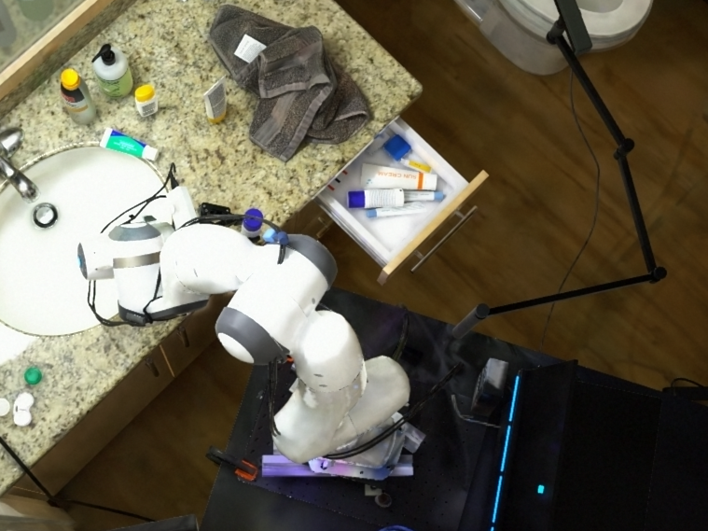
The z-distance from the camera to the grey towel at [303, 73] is 2.41 m.
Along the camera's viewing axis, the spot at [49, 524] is 2.70 m out.
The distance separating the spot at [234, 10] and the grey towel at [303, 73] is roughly 0.22 m.
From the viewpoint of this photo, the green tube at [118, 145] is 2.43 m away.
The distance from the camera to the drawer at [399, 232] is 2.57 m.
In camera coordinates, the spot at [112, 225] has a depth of 2.53 m.
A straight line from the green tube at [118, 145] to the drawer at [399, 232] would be 0.62 m long.
